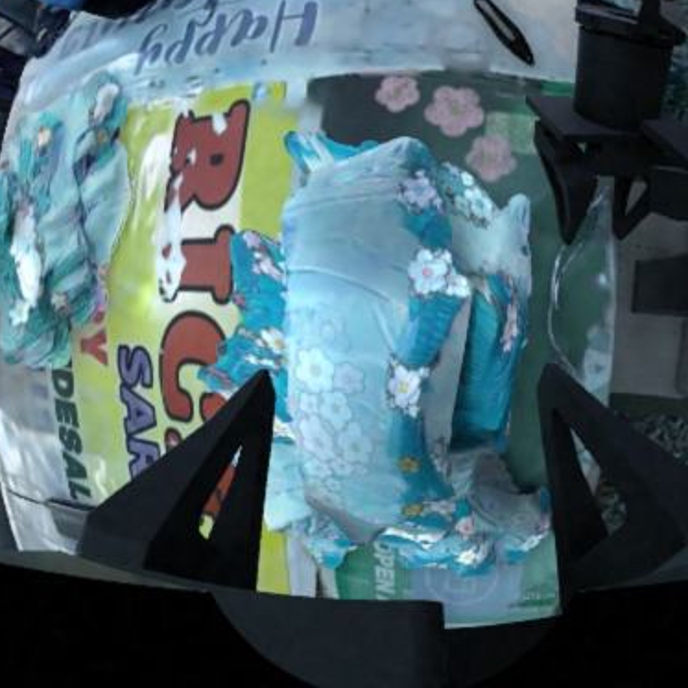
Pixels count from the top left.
> Is the light blue floral garment at pixel [367, 277] more than 0.04 m in width?
yes
> Work out how far the light blue floral garment at pixel [367, 277] is from the camera's viewpoint. (Unit: m) Round it.
0.20 m
